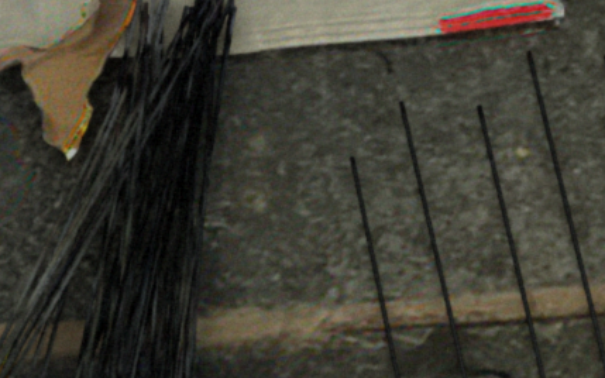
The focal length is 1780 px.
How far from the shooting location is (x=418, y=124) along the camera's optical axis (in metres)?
0.830

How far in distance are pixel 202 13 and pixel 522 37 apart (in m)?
0.153

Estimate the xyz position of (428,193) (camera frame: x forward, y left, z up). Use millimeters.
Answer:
(811, -57, -2)

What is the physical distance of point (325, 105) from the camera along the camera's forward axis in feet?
2.772

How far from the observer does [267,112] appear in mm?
849

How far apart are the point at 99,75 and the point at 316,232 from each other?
13.5cm

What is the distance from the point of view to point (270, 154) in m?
0.838

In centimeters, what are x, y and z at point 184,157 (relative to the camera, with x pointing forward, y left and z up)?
(81.9, 5.5, 1.5)

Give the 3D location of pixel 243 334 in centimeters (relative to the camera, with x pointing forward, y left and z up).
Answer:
(79.6, 2.6, -6.5)

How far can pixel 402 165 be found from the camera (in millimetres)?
821

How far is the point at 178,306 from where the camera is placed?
77.4cm

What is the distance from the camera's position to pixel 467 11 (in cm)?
84.6

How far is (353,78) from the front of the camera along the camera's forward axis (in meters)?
0.849

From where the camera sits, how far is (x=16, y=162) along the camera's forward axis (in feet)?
2.834
